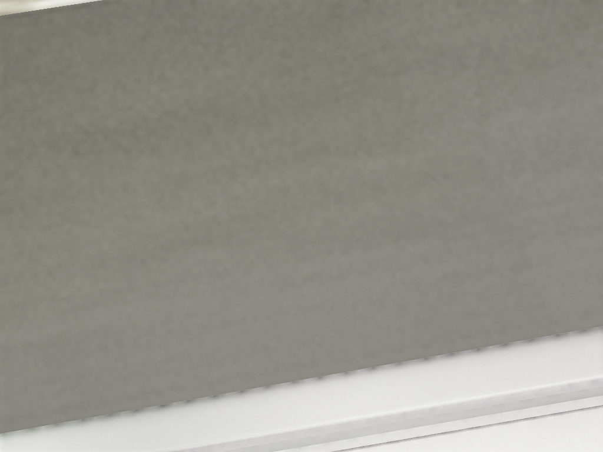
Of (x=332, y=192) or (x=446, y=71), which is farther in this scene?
(x=332, y=192)

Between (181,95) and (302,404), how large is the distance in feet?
0.487

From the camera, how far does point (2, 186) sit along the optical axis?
35.6 centimetres

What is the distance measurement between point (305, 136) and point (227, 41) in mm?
41

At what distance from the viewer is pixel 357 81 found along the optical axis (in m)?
0.349

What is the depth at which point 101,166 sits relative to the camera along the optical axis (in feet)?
1.170

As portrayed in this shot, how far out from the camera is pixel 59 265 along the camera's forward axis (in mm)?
387

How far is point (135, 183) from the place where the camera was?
0.365m

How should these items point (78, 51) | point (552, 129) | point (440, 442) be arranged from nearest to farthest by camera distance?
point (78, 51) < point (552, 129) < point (440, 442)

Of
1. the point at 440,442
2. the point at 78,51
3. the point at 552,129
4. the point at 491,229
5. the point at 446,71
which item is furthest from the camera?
the point at 440,442

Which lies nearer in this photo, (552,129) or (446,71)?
(446,71)

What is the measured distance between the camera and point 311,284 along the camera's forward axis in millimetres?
418

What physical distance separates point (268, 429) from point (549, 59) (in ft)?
0.509

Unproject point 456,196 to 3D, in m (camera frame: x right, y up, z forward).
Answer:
(0.039, 0.007, 0.396)

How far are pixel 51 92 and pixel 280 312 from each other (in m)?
0.118

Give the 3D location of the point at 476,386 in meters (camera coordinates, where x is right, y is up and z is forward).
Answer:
(0.051, -0.047, 0.466)

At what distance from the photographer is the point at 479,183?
1.290 ft

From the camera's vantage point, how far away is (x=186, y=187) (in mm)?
370

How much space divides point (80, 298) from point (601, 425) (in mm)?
159

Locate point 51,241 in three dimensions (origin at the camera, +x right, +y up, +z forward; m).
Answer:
(-0.059, -0.004, 0.378)

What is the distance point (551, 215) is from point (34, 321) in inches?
5.36

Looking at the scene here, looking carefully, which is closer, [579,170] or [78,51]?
[78,51]

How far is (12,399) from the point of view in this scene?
1.440 feet
